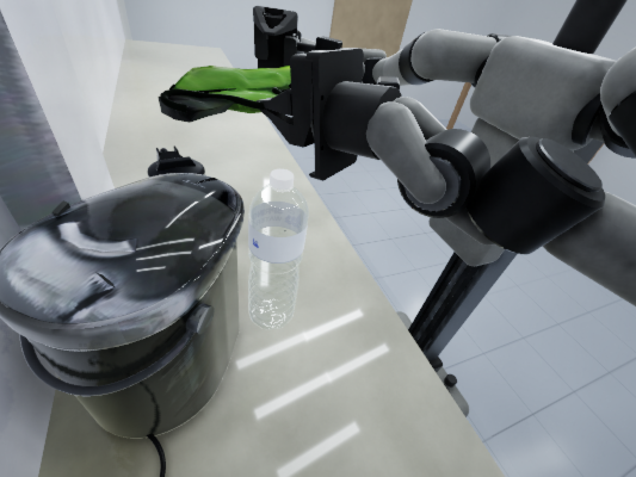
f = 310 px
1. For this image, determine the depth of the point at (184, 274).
approx. 0.313m
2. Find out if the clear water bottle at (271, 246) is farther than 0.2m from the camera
yes
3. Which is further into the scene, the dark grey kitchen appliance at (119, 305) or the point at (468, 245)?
the point at (468, 245)
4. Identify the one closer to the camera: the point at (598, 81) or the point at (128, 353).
the point at (128, 353)
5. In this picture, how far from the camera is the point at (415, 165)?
approx. 0.215m
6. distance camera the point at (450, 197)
approx. 0.219m
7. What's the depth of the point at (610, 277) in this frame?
approx. 0.208m
